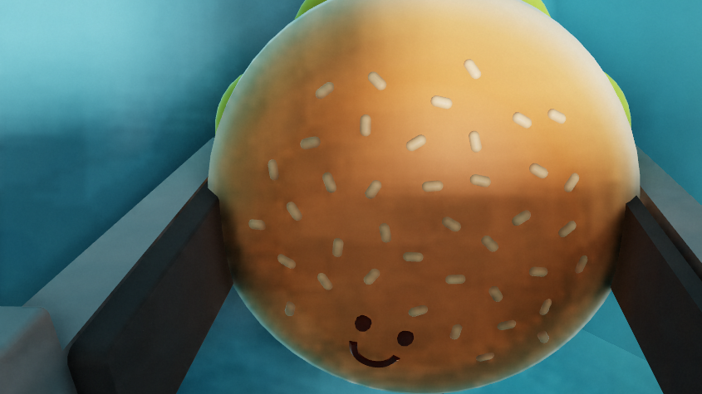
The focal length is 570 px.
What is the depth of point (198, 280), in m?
0.06
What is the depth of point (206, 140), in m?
0.10
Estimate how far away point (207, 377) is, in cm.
10.9
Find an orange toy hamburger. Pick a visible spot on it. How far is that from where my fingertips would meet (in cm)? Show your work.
Where the fingertips would meet: pixel (422, 182), depth ≈ 8.6 cm
Orange toy hamburger: pixel (400, 113), depth ≈ 5.9 cm
Ahead = object depth − fingertip depth = 5.9 − 8.6 = -2.7 cm
Right of the fingertips ≈ -0.2 cm
Down from the fingertips ≈ -0.6 cm
Total distance = √(ahead² + right² + down²) = √((-2.7)² + (-0.2)² + (-0.6)²) = 2.8 cm
